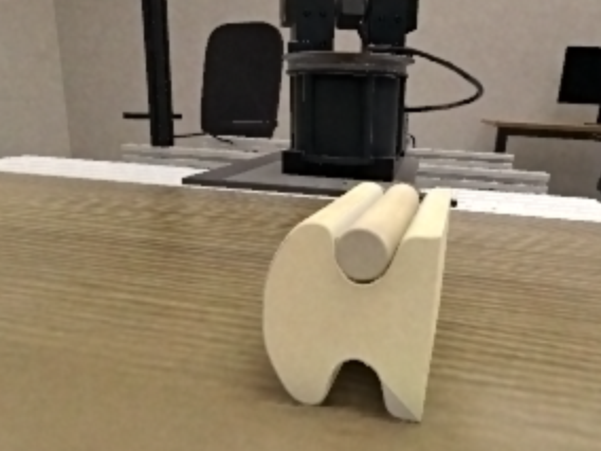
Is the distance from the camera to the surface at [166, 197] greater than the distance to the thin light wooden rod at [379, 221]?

yes

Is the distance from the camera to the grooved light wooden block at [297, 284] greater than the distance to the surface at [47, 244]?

no

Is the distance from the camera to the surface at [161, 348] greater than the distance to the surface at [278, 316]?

yes

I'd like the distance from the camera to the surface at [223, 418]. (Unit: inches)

3.1 inches

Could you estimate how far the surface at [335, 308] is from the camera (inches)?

3.0 inches

